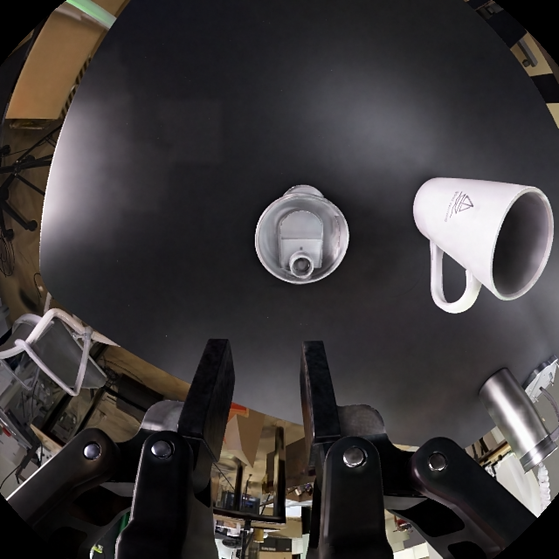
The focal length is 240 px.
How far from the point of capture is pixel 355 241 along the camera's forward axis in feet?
0.776

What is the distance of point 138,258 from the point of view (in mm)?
247

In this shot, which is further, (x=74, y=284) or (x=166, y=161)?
(x=74, y=284)

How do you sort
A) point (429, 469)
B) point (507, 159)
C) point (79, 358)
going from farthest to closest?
point (79, 358) > point (507, 159) > point (429, 469)

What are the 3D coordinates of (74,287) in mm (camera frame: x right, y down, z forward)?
(-301, 12, 267)

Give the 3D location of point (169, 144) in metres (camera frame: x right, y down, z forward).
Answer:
(-0.107, -0.132, 0.195)

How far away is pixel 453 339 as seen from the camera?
0.972 ft

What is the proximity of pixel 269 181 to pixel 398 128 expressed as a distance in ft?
0.459

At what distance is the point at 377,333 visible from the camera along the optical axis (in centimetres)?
28.7

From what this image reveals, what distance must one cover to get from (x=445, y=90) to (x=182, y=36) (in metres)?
0.277

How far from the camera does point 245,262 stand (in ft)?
0.815

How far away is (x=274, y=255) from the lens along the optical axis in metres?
0.242

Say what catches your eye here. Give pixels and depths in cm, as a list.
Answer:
- cup lid [315, 238]: 22.5 cm
- white mug [519, 235]: 13.4 cm
- silver cup [503, 383]: 30.9 cm

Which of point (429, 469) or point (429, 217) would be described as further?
point (429, 217)

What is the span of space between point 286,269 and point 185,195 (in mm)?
127

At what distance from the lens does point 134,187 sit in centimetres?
21.2

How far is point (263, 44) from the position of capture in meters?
0.151

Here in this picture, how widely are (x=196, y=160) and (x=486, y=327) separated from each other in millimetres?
470
